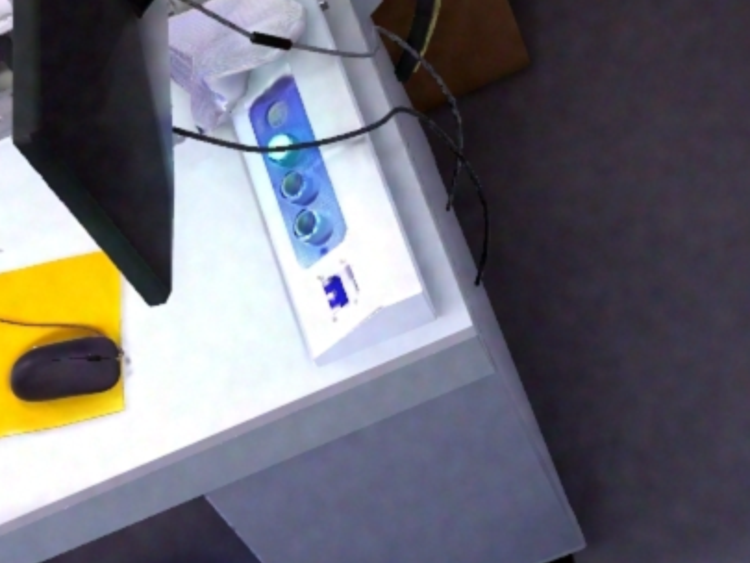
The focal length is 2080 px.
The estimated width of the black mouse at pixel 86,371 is 6 centimeters.
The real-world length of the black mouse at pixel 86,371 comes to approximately 11 centimeters.
